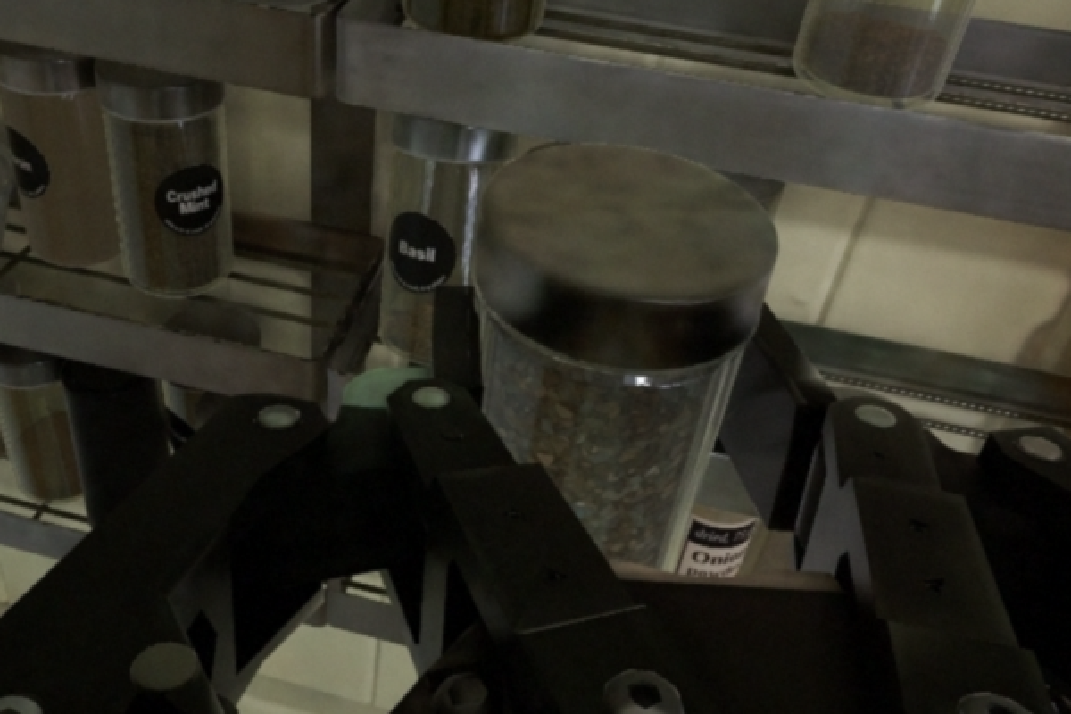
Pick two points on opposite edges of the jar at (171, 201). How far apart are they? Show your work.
Physical size ≈ 4.2 cm
Edge pixels: (114, 205), (229, 198)
Apparent size = √((229 - 114)² + (205 - 198)²) = 115 px
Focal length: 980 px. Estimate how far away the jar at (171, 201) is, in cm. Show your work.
Depth = focal length · physical size / apparent size = 980 · 4.2 / 115 = 35.8 cm
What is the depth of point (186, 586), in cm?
9.3
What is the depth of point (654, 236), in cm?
14.1
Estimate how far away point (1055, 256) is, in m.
0.35
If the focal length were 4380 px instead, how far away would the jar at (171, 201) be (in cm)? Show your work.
Depth = focal length · physical size / apparent size = 4380 · 4.2 / 115 = 160.0 cm
